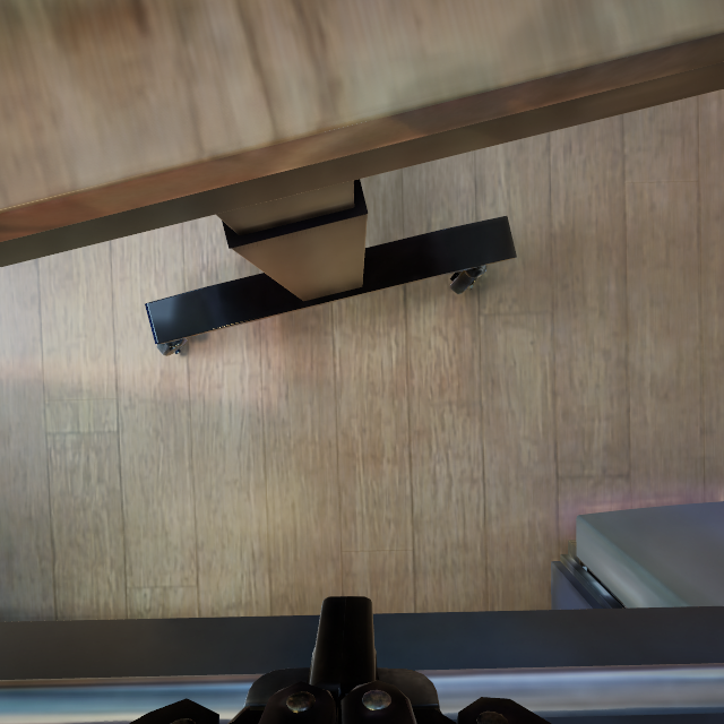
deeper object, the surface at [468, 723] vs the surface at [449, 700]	the surface at [449, 700]
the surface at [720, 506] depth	925 millimetres
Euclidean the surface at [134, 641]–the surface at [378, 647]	126 millimetres
